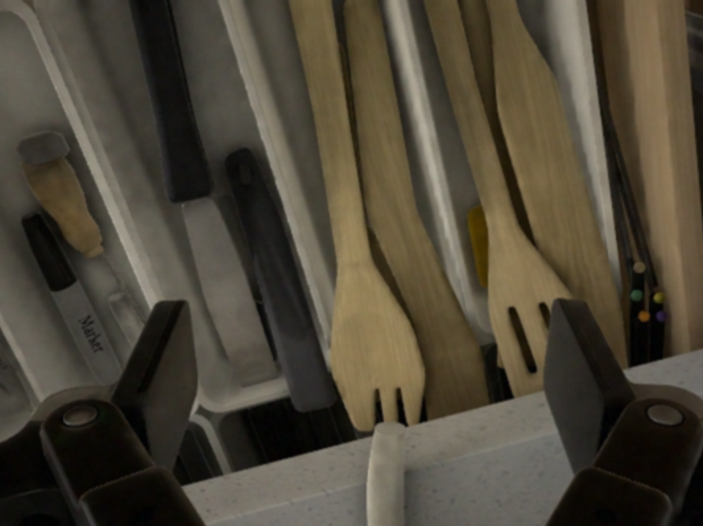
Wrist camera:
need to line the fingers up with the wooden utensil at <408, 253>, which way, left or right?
Right
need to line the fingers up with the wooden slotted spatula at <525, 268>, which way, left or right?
Right
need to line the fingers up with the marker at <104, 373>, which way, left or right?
Left
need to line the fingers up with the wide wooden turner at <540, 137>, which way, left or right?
Right
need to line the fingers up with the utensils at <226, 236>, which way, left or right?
Left
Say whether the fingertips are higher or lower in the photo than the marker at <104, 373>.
Higher
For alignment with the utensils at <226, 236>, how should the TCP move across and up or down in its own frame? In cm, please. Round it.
Left by 8 centimeters and down by 12 centimeters
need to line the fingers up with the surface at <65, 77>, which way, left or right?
Left
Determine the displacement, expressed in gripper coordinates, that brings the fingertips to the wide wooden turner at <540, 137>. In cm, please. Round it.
Right by 11 centimeters, down by 6 centimeters and forward by 32 centimeters
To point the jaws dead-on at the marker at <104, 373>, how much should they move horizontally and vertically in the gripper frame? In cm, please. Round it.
Left by 18 centimeters and down by 22 centimeters
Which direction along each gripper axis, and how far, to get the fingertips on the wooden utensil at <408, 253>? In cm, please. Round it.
Right by 3 centimeters, down by 13 centimeters and forward by 31 centimeters
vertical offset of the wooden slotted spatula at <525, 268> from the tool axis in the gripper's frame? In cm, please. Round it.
Down by 13 centimeters
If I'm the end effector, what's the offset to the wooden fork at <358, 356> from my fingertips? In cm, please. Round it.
Left by 0 centimeters, down by 19 centimeters and forward by 29 centimeters
